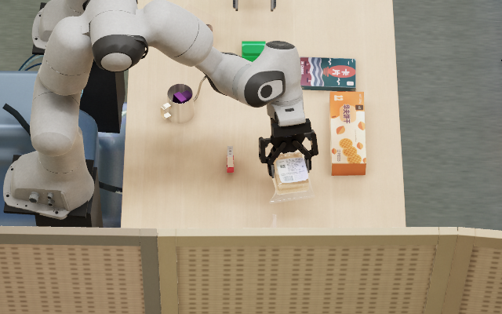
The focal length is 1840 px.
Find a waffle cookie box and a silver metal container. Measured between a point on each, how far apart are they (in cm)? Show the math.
Waffle cookie box: at (347, 118), depth ≈ 462.6 cm
Silver metal container: at (183, 111), depth ≈ 463.7 cm
Offset across the image ≈ 41.2 cm
Depth offset = 463.7 − 462.6 = 1.1 cm
Total distance = √(offset across the image² + depth offset²) = √(41.2² + 1.1²) = 41.2 cm
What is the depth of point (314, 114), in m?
4.699
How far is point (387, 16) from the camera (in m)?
4.891
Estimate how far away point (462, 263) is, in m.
3.374
